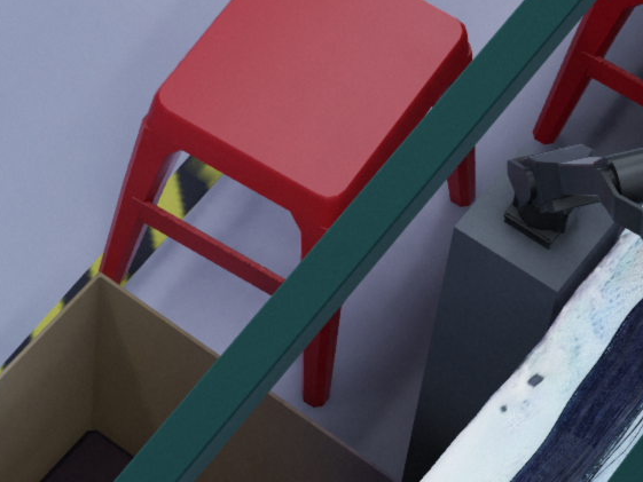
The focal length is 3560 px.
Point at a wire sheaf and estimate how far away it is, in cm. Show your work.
Position in the image: (630, 397)
Opposite edges: (612, 403), (640, 423)
Apparent size = sqrt((640 - 612)^2 + (423 - 403)^2) = 34 px
Actual size ≈ 3.8 cm
Distance = focal length * actual size / apparent size = 3560 * 3.8 / 34 = 397.9 cm
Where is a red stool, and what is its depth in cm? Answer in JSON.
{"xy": [295, 54], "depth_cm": 452.6}
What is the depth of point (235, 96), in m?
4.482
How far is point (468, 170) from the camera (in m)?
4.830
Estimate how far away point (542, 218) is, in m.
3.969
